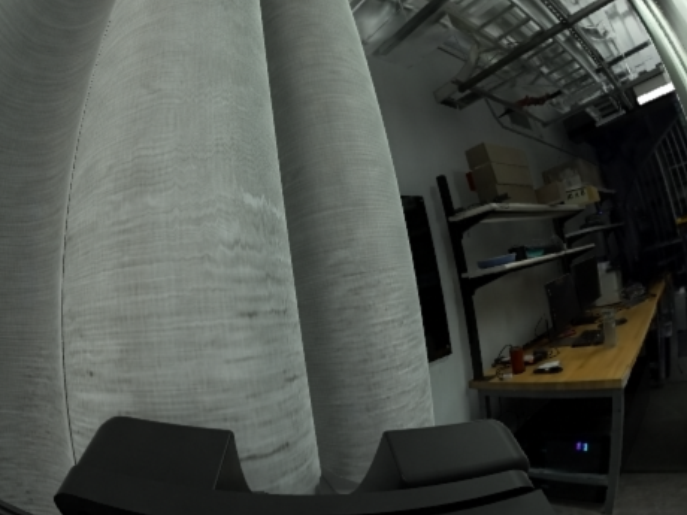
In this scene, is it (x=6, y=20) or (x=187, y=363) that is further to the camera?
(x=6, y=20)

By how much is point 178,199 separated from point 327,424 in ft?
0.450

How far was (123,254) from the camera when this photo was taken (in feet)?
0.272

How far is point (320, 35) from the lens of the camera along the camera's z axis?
19.8cm

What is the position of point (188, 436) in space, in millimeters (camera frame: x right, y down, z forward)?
(-20, 24, 42)

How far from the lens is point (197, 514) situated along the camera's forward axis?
0.098 feet

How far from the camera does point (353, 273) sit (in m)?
0.176

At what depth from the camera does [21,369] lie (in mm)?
118

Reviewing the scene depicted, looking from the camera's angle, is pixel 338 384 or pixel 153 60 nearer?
pixel 153 60

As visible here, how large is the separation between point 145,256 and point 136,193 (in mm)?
18

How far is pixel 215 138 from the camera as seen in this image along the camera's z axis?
3.85 inches

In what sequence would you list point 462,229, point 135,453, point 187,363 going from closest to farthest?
point 135,453
point 187,363
point 462,229

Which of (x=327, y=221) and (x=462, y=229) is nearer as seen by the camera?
(x=327, y=221)

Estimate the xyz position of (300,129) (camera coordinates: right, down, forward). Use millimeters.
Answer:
(-22, -70, 189)

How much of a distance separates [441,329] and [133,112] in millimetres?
1977

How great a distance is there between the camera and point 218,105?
0.331ft

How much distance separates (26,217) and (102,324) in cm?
11.8

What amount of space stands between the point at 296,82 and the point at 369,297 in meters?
0.127

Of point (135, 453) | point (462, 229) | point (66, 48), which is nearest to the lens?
point (135, 453)

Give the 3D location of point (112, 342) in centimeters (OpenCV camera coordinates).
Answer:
(-5.8, 2.3, 7.8)

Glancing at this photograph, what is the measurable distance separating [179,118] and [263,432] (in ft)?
0.298

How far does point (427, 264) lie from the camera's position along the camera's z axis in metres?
1.960

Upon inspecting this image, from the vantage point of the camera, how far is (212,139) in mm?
97
